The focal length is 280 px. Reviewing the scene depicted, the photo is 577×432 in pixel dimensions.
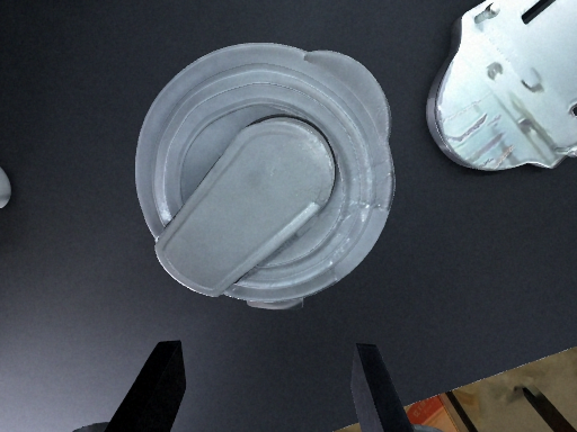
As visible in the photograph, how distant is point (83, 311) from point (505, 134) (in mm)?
559

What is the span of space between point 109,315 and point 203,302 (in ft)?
0.437

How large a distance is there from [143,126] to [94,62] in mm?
292

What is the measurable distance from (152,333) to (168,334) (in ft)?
0.073

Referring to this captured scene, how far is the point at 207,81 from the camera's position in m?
0.082

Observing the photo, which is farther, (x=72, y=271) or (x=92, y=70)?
(x=72, y=271)

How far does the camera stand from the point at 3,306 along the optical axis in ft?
1.247

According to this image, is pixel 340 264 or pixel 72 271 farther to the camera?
pixel 72 271

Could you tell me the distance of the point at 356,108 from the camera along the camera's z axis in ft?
0.279

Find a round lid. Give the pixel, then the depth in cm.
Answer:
[287, 178], 8.5 cm

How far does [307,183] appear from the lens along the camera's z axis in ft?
0.278

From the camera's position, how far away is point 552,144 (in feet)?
0.959

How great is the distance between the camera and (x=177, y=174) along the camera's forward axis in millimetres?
90

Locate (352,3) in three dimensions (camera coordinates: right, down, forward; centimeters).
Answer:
(6.3, -21.0, 27.5)

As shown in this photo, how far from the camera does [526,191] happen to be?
32.7cm

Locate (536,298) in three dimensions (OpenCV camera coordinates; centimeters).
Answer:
(33.0, 11.0, 36.8)

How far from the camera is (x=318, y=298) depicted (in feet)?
1.219
